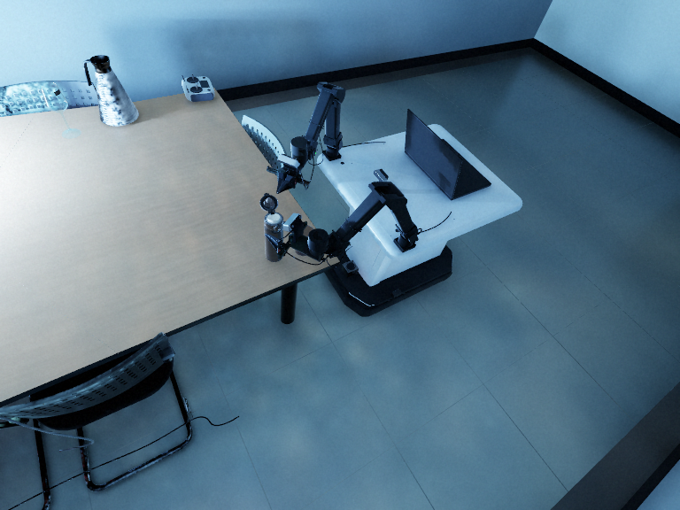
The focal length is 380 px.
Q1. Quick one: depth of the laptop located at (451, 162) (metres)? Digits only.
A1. 1.62

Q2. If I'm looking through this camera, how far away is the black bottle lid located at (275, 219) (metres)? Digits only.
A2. 1.27

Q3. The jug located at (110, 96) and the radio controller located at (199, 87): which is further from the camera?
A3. radio controller

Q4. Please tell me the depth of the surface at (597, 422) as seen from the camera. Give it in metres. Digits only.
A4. 1.99

